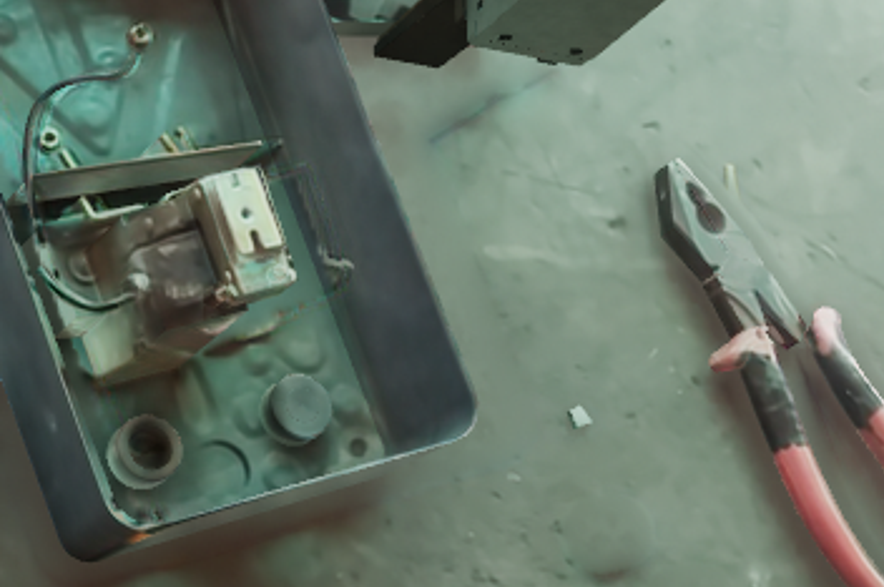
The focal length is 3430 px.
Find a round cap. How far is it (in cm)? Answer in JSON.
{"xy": [310, 402], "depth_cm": 116.4}
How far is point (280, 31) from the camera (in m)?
1.191
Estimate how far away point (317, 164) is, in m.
1.189
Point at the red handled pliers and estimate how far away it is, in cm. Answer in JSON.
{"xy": [679, 214], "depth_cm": 127.1}
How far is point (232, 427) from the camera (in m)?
1.160
